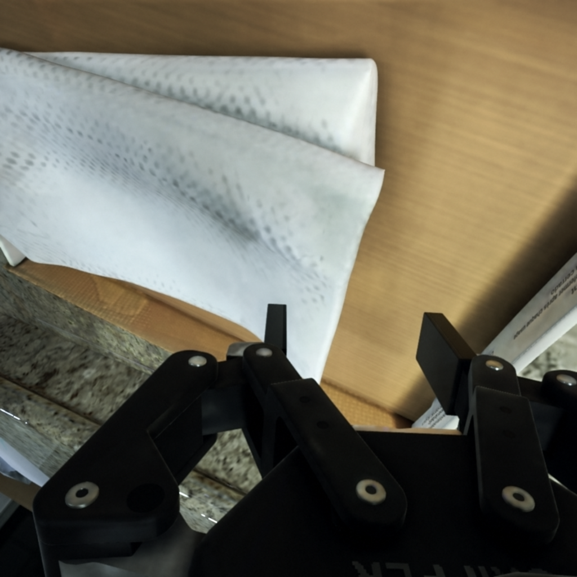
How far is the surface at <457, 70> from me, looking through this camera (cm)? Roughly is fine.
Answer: Close to 17 cm.
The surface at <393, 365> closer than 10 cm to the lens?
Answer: No
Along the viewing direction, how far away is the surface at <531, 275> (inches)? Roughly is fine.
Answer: Depth: 9 in.
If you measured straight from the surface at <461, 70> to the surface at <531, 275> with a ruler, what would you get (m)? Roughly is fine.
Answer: roughly 0.11 m
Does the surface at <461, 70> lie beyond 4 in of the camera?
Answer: Yes
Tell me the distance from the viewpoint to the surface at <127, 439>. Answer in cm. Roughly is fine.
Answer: Somewhere near 9 cm.
